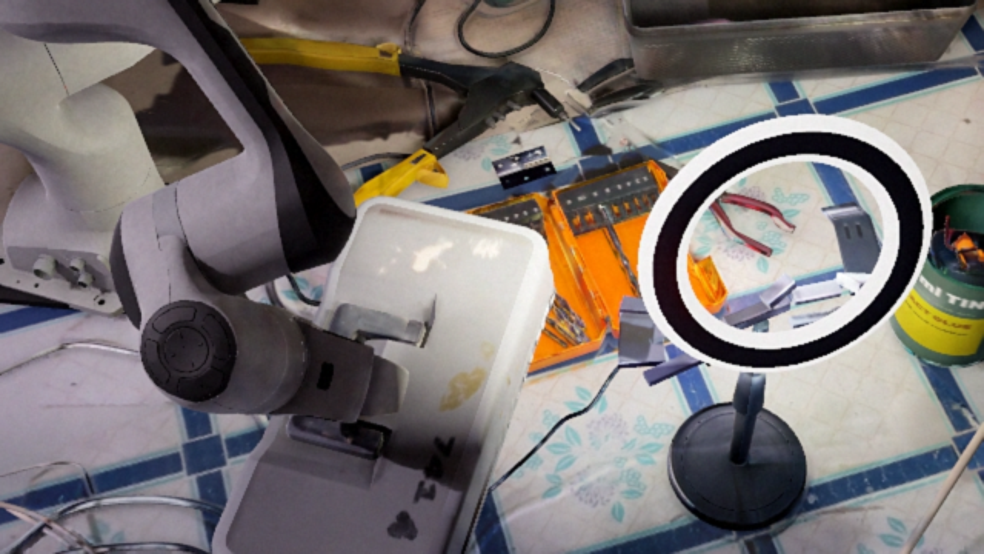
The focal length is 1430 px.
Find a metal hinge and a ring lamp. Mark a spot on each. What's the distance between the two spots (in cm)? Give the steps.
Metal hinge: pixel (525, 166), depth ~ 163.3 cm
Ring lamp: pixel (715, 482), depth ~ 139.4 cm
Gap in the image plane ~ 37.1 cm
Depth gap = 163.3 - 139.4 = 23.9 cm
Straight-line distance = sqrt(gap in the image plane**2 + depth gap**2) = sqrt(37.1**2 + 23.9**2) = 44.1 cm
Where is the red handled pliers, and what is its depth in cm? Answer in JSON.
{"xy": [749, 202], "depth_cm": 158.3}
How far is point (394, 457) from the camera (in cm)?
121.6
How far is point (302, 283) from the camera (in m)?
1.568
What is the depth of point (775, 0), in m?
1.754
